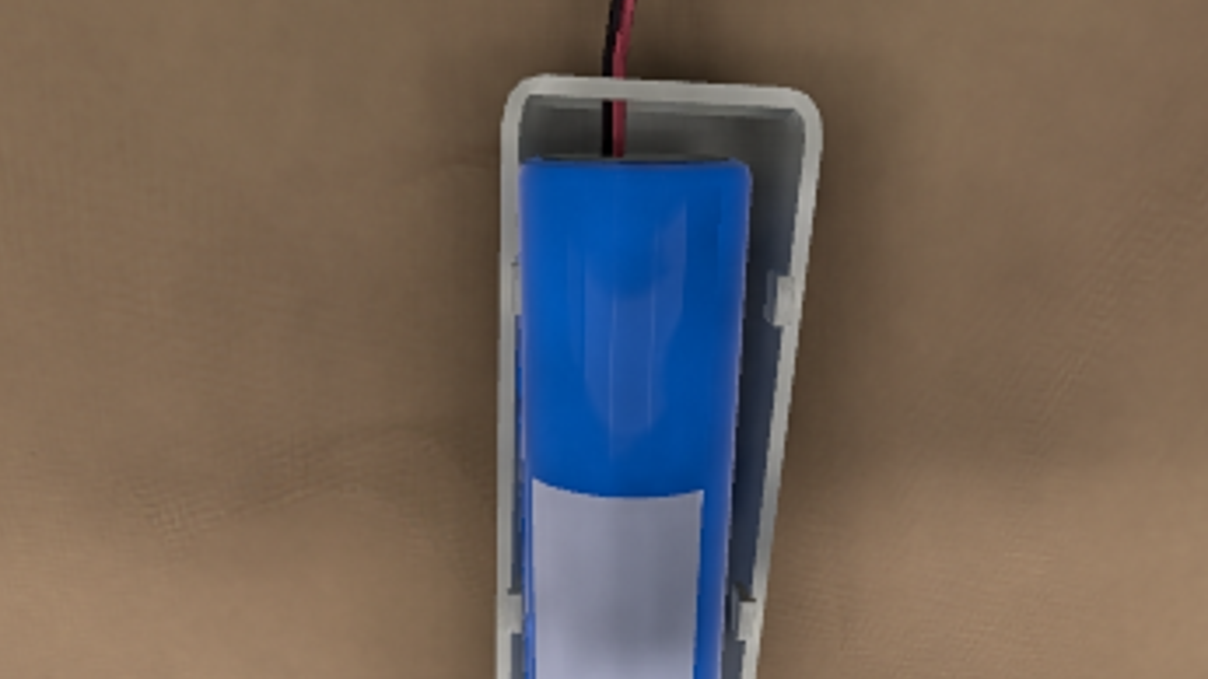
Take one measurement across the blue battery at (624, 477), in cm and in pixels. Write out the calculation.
Physical size ≈ 2.2 cm
Edges: (519, 477), (730, 477)
Size in the image = 730 − 519 = 211 px
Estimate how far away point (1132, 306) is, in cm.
10.9
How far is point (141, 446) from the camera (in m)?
0.12
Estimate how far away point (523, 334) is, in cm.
8.9
